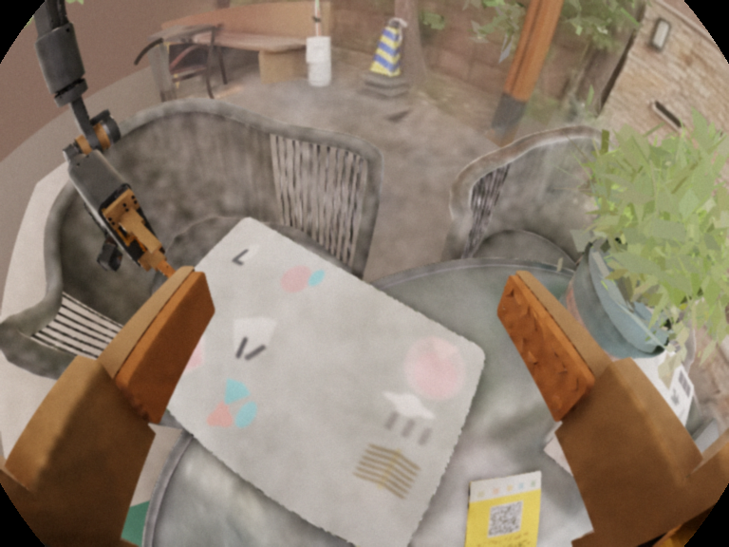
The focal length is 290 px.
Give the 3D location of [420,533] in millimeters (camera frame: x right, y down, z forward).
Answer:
(47, 218, 171)

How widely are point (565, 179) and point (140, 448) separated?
2.908 feet

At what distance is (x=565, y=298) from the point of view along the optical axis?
262 millimetres

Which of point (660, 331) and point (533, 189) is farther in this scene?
point (533, 189)

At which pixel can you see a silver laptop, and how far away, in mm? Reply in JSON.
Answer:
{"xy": [305, 397], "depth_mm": 216}

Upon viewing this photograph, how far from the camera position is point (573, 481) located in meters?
0.187

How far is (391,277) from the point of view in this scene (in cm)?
30.8

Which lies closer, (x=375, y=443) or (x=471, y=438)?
(x=375, y=443)

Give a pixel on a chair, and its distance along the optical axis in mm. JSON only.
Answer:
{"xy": [196, 176], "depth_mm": 610}

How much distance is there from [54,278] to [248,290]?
35.7cm

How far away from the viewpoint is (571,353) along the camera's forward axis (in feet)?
0.134

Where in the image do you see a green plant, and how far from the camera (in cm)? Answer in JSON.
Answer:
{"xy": [626, 315], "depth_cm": 19.9}

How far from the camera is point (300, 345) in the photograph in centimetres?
24.1

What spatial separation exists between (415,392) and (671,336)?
25.5 centimetres

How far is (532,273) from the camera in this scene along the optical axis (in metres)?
0.327

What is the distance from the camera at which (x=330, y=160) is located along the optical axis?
5.215ft

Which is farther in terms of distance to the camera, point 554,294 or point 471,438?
point 554,294

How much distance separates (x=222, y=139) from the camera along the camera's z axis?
565mm

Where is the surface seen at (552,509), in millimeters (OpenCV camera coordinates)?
(185, 231, 173)

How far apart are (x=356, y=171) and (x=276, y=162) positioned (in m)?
0.475
